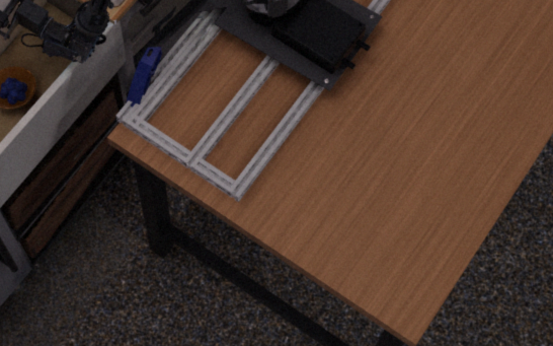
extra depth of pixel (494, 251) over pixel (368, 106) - 0.48 m.
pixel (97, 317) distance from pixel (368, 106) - 0.73 m.
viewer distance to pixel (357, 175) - 1.61 m.
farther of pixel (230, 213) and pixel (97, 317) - Pixel (97, 317).
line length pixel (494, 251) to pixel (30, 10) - 1.05 m.
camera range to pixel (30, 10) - 1.59 m.
